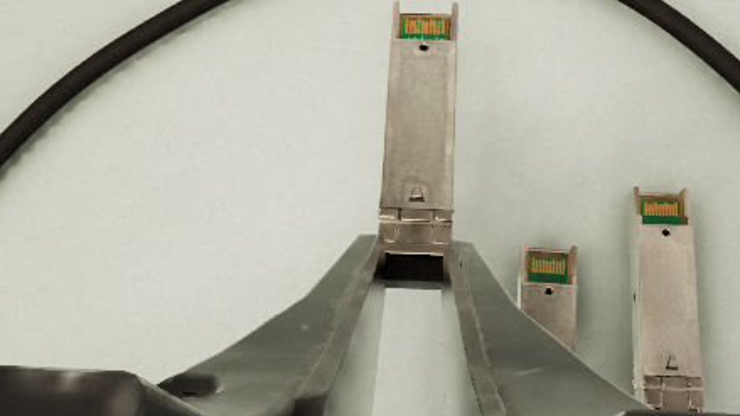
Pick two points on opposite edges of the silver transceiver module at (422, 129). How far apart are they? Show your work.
Physical size ≈ 1.4 cm
Endpoints: (384, 129), (454, 130)
Size in the image = √((454 − 384)² + (130 − 129)²) = 70 px
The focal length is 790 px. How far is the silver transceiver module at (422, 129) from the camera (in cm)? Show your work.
Depth = focal length × physical size / size in the image = 790 × 1.4 / 70 = 15.8 cm
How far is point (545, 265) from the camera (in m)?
0.197
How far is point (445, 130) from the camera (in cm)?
15.2
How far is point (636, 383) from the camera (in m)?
0.190
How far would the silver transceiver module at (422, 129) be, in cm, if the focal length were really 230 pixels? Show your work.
Depth = focal length × physical size / size in the image = 230 × 1.4 / 70 = 4.6 cm
